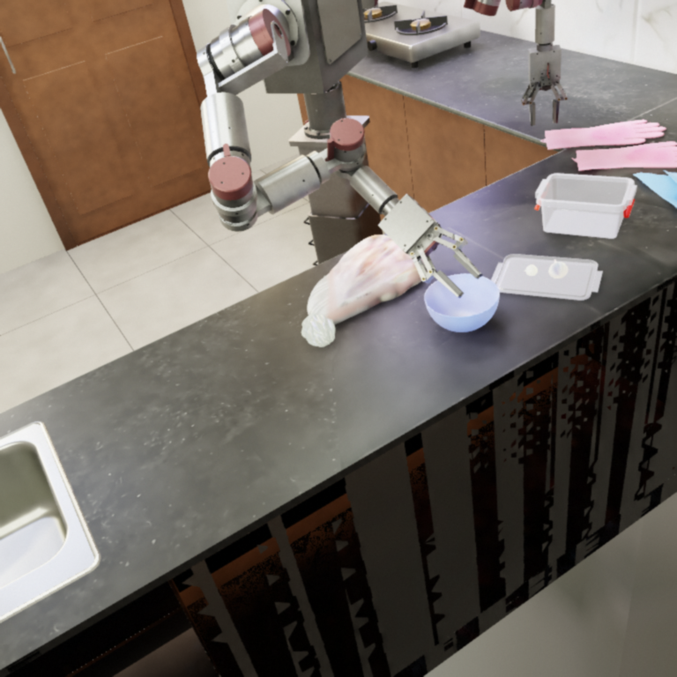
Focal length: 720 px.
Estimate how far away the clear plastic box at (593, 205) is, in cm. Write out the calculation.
Actual size ≈ 21.3 cm
Opposite edges: (536, 202), (631, 208)
Apparent size = √((631 − 536)² + (208 − 202)²) = 95 px
Depth = focal length × actual size ÷ apparent size = 720 × 21.3 ÷ 95 = 161.4 cm
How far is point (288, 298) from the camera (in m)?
1.675
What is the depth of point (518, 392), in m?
1.408
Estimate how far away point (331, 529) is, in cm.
204.0
